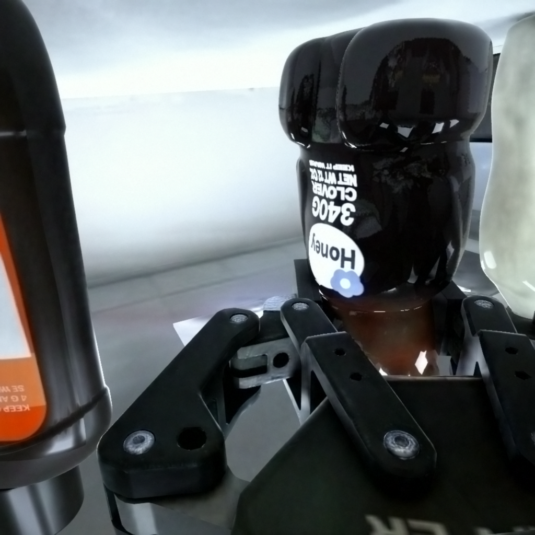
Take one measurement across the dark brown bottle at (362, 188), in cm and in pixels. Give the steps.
True size ≈ 5.6 cm
Endpoints: (296, 179), (472, 205)
Size in pixels = sqrt((472 - 296)^2 + (205 - 179)^2) = 178 px
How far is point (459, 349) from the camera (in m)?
0.128
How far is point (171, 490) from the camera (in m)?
0.076
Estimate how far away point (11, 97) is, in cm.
8.9
